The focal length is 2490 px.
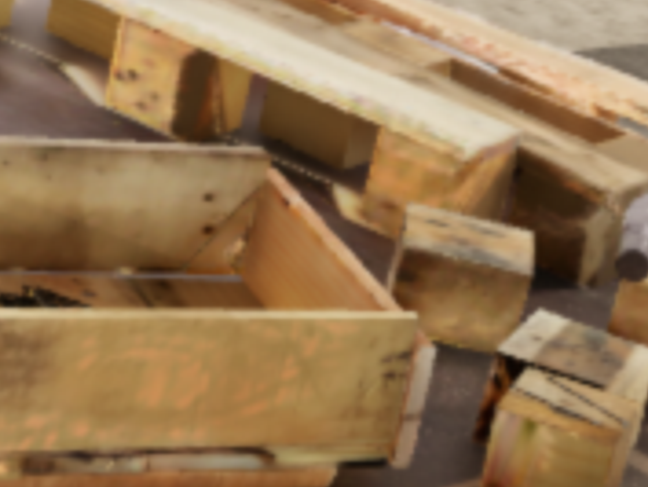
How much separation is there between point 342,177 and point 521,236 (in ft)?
0.867

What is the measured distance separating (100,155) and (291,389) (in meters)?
0.252

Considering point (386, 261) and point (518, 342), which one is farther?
point (386, 261)

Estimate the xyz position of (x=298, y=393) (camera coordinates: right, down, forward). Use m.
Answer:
(-0.015, 0.090, 1.494)

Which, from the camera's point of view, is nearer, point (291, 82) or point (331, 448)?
point (331, 448)

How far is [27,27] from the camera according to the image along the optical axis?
223.0 centimetres

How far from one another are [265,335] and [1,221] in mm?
258

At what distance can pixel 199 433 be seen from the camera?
1474 mm

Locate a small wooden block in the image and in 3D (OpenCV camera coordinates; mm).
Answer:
(569, 455), at (150, 130, 1524)

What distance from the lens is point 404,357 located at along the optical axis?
151.8 cm

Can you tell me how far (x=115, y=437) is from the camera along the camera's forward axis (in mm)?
1449

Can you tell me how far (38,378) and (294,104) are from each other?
2.338ft

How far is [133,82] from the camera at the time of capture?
6.783ft

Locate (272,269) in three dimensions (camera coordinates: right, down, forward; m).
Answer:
(-0.035, 0.017, 1.705)

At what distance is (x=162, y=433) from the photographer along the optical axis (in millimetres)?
1462

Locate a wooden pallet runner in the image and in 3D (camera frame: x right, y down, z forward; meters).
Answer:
(587, 89), at (0.229, -0.133, 2.152)

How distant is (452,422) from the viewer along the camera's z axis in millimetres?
1667

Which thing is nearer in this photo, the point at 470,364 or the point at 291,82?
the point at 470,364

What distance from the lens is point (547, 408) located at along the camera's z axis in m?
1.545
